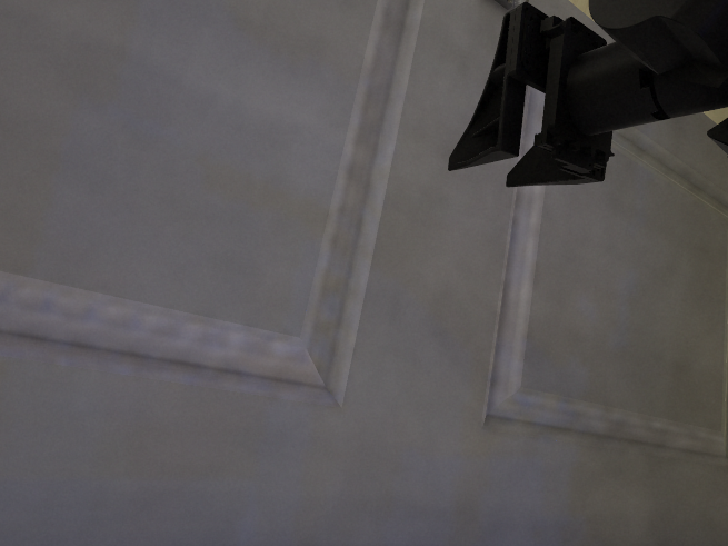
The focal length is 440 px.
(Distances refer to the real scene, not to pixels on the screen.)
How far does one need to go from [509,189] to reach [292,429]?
0.384 metres

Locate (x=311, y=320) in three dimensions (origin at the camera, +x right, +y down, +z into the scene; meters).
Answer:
(-0.049, 0.045, 0.414)

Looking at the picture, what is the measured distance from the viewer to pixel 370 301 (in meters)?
0.444

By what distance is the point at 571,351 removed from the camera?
0.573 m

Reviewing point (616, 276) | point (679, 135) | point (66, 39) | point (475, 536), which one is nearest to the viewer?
point (66, 39)

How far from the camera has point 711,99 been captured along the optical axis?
24.5 centimetres

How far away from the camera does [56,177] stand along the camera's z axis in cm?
33.8

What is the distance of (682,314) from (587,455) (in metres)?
0.323

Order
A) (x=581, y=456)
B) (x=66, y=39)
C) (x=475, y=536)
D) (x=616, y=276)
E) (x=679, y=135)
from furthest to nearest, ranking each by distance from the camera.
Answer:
(x=679, y=135)
(x=616, y=276)
(x=581, y=456)
(x=475, y=536)
(x=66, y=39)

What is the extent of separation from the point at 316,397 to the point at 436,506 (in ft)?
0.595

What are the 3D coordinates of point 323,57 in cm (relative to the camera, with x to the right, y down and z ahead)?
(-4.0, -21.9, 45.2)

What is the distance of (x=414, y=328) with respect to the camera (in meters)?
0.463

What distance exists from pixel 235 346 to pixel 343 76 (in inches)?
11.55

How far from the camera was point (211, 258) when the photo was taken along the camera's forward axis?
1.250 ft

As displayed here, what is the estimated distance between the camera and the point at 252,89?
0.414m

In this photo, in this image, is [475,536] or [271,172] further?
[475,536]

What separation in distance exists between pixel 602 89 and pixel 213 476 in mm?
408

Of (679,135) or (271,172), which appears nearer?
(271,172)

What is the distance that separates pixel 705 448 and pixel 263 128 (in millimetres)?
846

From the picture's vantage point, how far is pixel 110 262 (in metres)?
0.347

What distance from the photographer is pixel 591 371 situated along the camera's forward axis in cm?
58.7

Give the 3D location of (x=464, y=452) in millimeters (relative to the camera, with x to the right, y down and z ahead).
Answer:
(111, 198, 475)

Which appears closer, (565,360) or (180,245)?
(180,245)
